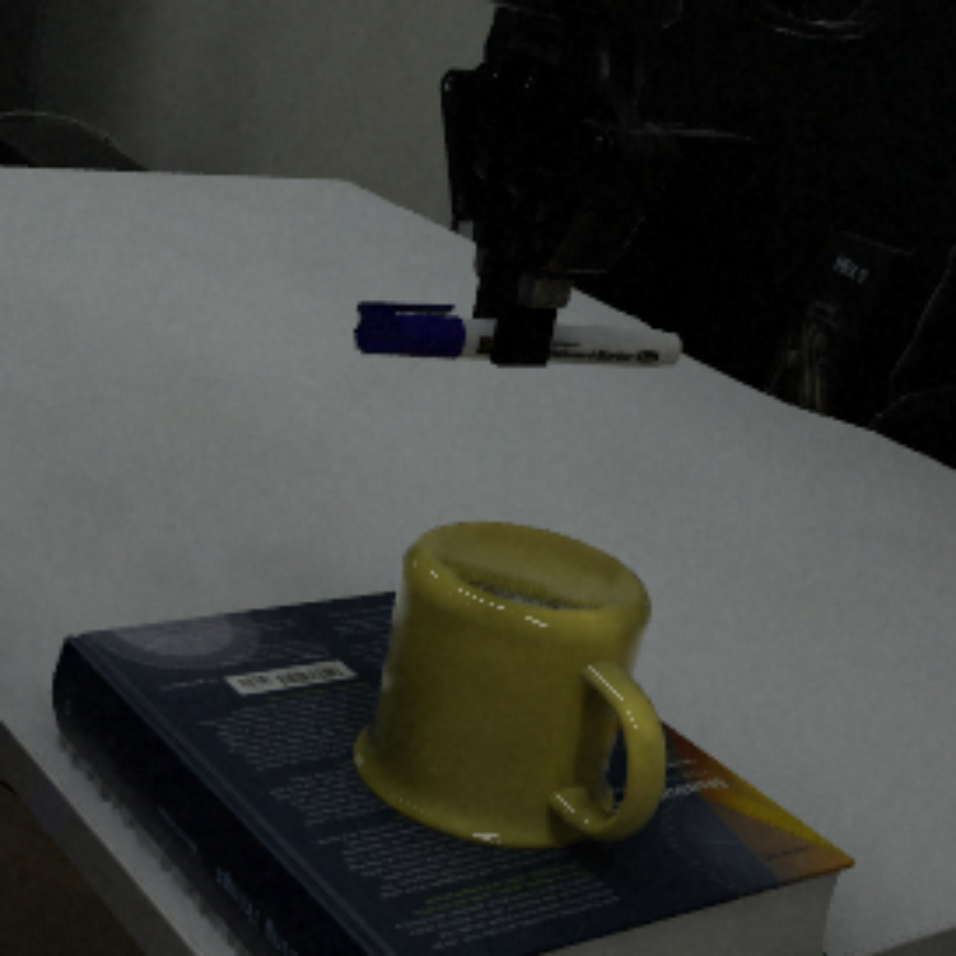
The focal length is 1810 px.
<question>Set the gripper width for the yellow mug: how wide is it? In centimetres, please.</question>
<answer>Roughly 10.1 centimeters</answer>
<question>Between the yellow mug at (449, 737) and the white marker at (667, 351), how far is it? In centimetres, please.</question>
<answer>Roughly 17.6 centimeters</answer>
